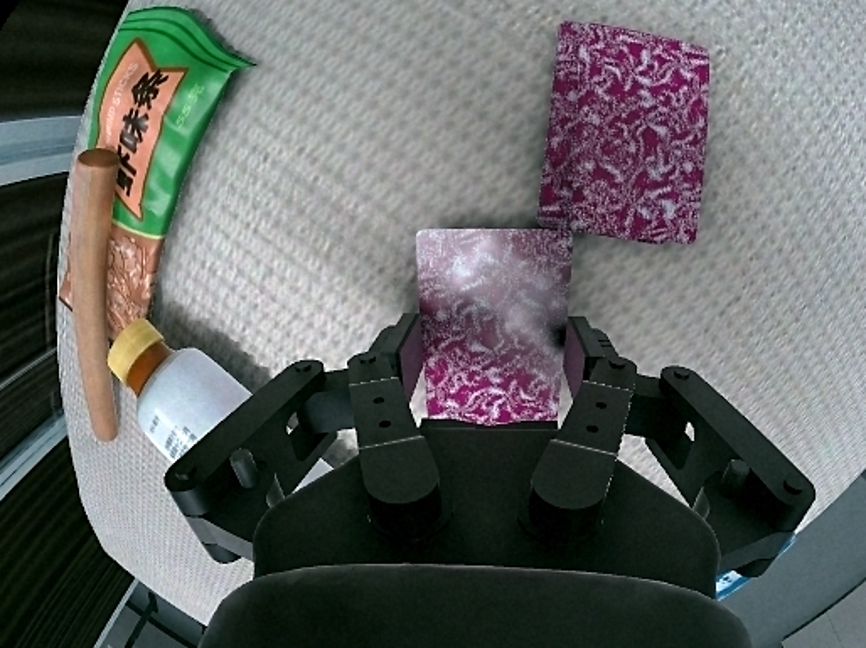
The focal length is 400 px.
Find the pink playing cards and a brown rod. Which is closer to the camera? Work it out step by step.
Pink playing cards: at (489, 276), depth ≈ 14.1 cm
Brown rod: at (90, 162), depth ≈ 10.3 cm
Depths: 10.3 < 14.1
Answer: brown rod
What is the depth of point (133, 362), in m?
0.144
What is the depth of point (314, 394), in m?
0.103
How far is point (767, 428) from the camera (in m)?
0.195
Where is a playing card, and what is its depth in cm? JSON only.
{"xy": [620, 148], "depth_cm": 13.6}
